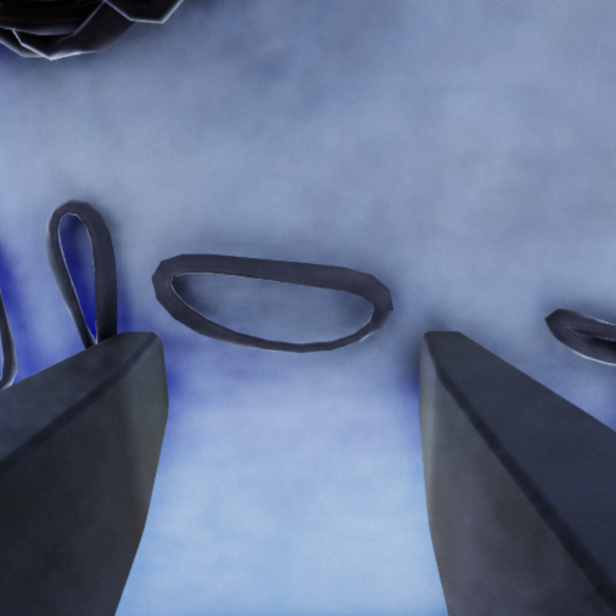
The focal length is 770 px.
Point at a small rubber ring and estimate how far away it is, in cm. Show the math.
Location: (173, 268)
Opposite edges: (155, 294), (390, 316)
Size in pixels = sqrt((390 - 155)^2 + (316 - 294)^2) = 236 px
Actual size ≈ 2.5 cm
Depth = focal length * actual size / size in pixels = 770 * 2.5 / 236 = 8.2 cm
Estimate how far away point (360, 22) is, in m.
0.073
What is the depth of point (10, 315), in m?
0.085
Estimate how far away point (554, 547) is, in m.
0.044
